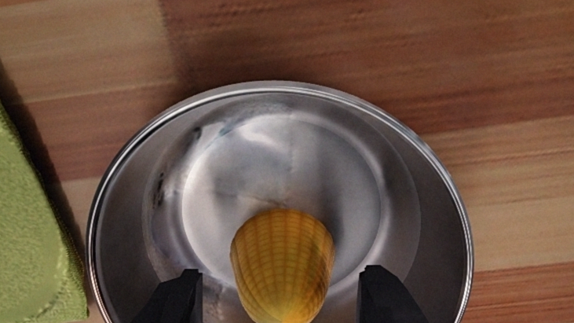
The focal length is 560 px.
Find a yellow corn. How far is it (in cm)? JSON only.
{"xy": [285, 270], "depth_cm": 18.2}
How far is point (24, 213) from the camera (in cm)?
19.9
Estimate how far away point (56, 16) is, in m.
0.17
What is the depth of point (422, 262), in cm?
19.2
